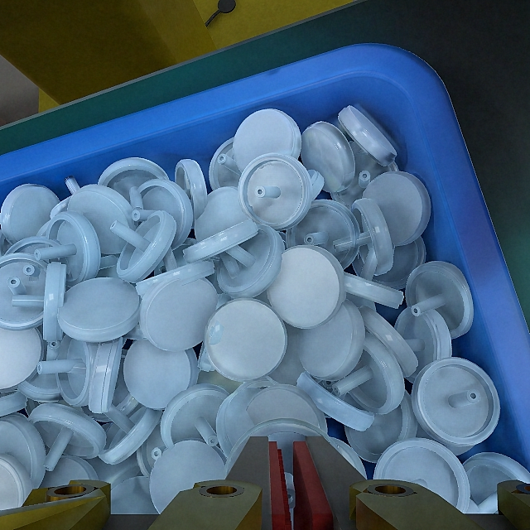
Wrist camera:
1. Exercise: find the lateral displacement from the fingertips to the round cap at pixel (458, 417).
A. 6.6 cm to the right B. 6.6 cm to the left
A
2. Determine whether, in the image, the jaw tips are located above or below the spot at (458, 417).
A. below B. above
A
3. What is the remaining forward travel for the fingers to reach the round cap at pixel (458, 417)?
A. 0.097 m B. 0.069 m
B
